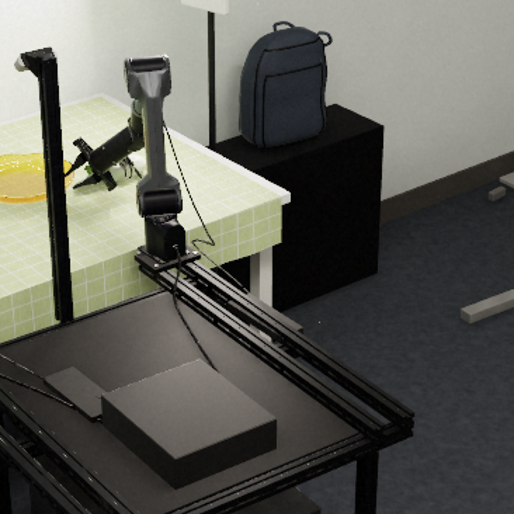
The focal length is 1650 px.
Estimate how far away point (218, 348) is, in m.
3.406
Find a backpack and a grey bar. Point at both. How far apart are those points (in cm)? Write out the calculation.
Backpack: at (281, 77), depth ≈ 462.3 cm
Grey bar: at (469, 312), depth ≈ 485.6 cm
Difference in the image plane ≈ 86.5 cm
Depth difference = 485.6 - 462.3 = 23.3 cm
Straight-line distance = sqrt(difference in the image plane^2 + depth difference^2) = sqrt(86.5^2 + 23.3^2) = 89.6 cm
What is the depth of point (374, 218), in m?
5.022
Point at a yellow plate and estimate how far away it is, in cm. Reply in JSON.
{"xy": [27, 181], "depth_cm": 400.1}
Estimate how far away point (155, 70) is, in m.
3.543
